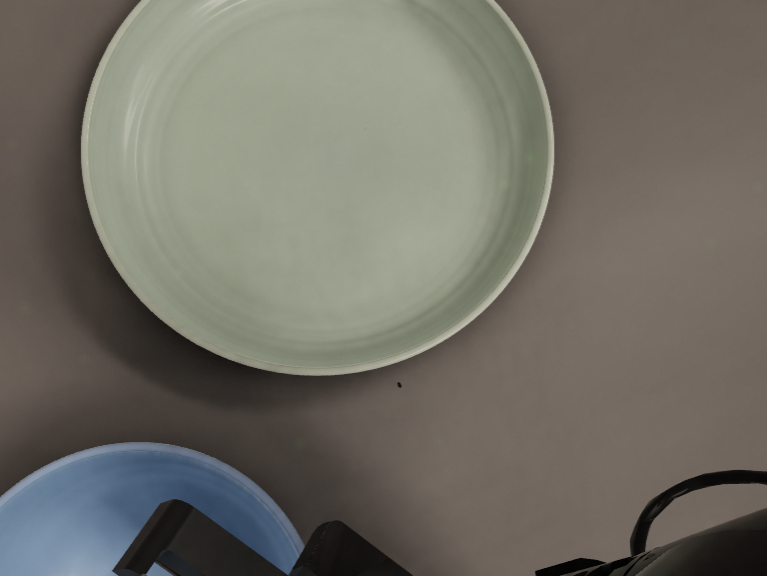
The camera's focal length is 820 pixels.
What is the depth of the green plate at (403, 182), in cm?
34.5
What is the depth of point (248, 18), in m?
0.377
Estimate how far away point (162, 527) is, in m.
0.170
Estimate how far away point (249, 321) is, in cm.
35.1
